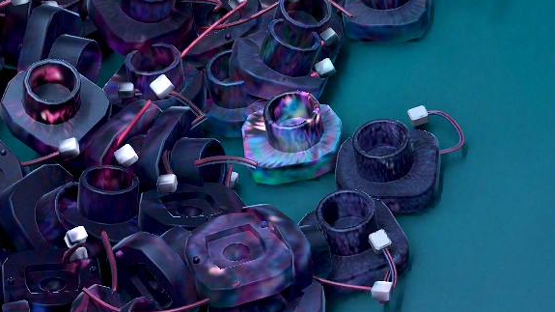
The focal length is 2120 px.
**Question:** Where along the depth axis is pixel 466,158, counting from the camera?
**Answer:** 53.6 cm

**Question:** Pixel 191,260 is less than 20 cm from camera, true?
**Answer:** nope

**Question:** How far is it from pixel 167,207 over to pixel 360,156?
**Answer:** 4.9 cm

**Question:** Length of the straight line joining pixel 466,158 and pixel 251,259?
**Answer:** 7.5 cm

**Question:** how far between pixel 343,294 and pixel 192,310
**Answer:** 3.9 cm

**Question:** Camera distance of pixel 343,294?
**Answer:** 50.7 cm

